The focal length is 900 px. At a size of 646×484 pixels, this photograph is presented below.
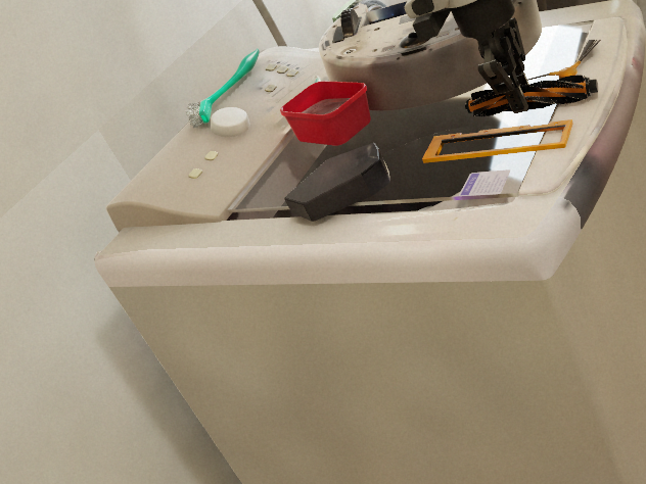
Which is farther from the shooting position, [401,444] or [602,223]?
[401,444]

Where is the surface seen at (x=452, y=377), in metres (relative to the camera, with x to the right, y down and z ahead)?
(0.167, 0.175, 1.154)

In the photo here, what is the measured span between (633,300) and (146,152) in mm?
882

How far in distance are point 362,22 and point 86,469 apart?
84.4cm

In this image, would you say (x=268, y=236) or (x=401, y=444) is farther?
(x=401, y=444)

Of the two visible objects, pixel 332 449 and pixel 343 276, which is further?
pixel 332 449

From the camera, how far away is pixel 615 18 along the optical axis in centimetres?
135.7

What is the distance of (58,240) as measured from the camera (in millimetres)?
1433

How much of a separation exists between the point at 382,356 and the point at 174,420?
56.0cm

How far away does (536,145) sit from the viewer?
44.04 inches

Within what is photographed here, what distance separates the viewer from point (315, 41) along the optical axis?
2.088m

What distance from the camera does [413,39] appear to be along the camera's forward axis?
1310 millimetres

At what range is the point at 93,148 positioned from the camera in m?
1.511

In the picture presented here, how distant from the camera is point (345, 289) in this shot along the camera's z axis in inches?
44.71

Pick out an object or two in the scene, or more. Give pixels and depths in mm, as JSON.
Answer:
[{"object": "dark dust box", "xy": [360, 167], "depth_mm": 1169}, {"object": "green scrub brush", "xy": [201, 113], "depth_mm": 1460}]

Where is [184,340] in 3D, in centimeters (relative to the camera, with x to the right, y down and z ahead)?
(-20.8, 14.8, 134.9)

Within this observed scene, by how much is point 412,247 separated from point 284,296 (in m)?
0.218

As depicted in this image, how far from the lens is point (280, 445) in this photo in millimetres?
1419
